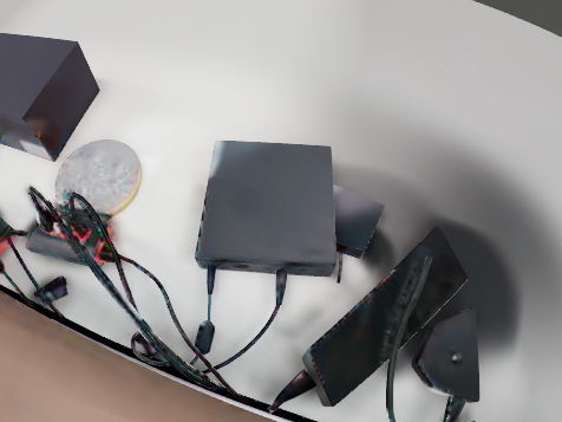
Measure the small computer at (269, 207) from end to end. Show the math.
Physical span ≈ 13.5 cm
Opposite edges: (204, 204), (333, 211)
Span in pixels = √((333 - 204)² + (211 - 204)²) = 129 px
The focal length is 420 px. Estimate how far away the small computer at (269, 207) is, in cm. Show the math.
Depth = focal length × physical span / span in pixels = 420 × 13.5 / 129 = 44.0 cm
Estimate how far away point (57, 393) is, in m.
0.40
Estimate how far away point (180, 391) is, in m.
0.39
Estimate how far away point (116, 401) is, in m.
0.40
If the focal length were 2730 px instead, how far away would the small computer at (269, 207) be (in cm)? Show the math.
Depth = focal length × physical span / span in pixels = 2730 × 13.5 / 129 = 285.7 cm
